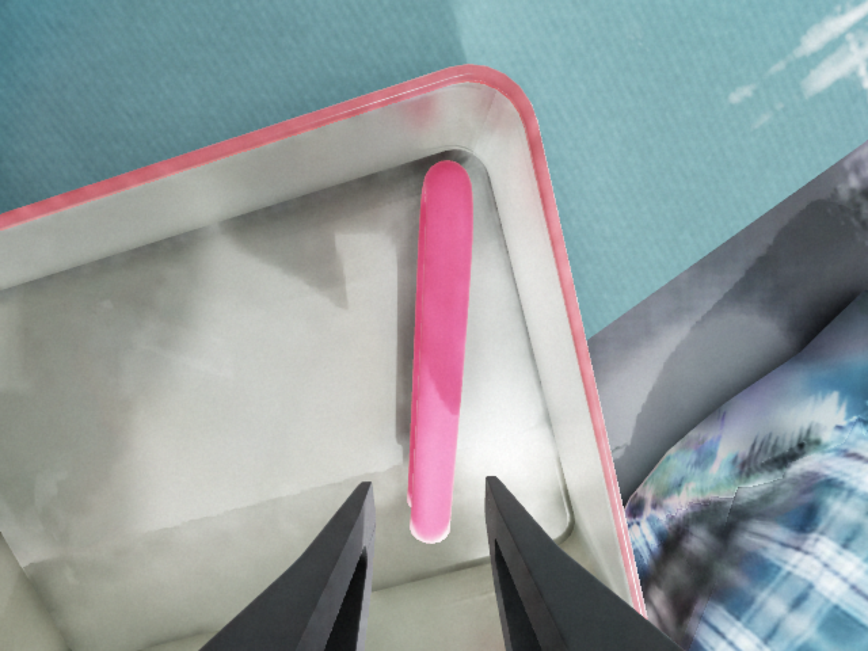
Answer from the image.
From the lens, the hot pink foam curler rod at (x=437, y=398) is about 11.6 cm away.
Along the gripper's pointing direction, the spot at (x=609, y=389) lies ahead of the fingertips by 5.4 cm.
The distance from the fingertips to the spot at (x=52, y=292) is 16.5 cm.
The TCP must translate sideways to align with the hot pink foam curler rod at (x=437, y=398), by 0.3 cm to the right.
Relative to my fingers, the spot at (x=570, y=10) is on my right.
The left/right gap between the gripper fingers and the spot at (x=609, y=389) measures 7.6 cm to the right.
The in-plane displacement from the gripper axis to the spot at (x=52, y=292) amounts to 14.6 cm to the left and 4.0 cm up.
